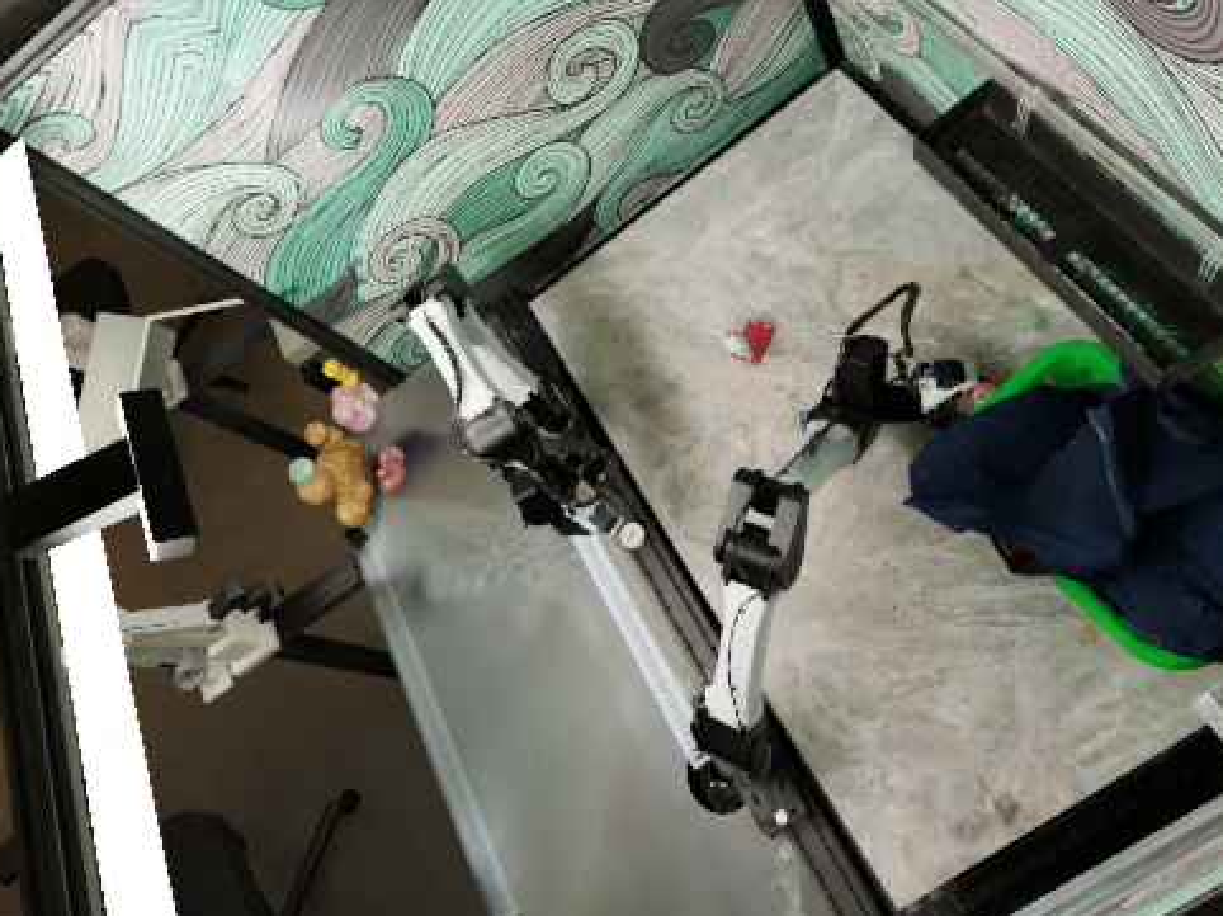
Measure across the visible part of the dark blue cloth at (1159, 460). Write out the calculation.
True size ≈ 25.7 cm
Edge pixels: (1091, 585), (1199, 390)
Apparent size = √((1199 - 1091)² + (585 - 390)²) = 223 px
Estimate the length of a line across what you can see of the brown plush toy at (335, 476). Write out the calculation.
True size ≈ 14.0 cm
Edge pixels: (319, 504), (357, 441)
Apparent size = √((357 - 319)² + (504 - 441)²) = 74 px
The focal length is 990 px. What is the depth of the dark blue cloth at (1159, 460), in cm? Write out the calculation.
Distance = focal length · true size / apparent size = 990 · 25.7 / 223 = 114.1 cm
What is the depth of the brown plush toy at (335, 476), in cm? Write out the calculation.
Distance = focal length · true size / apparent size = 990 · 14.0 / 74 = 187.3 cm
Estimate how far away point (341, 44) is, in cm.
137.1
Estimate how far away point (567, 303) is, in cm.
183.5
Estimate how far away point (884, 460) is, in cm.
146.0
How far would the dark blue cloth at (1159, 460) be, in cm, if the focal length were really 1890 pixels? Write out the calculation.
Distance = focal length · true size / apparent size = 1890 · 25.7 / 223 = 217.8 cm
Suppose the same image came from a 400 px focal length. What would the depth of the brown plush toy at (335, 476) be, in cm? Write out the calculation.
Distance = focal length · true size / apparent size = 400 · 14.0 / 74 = 75.7 cm
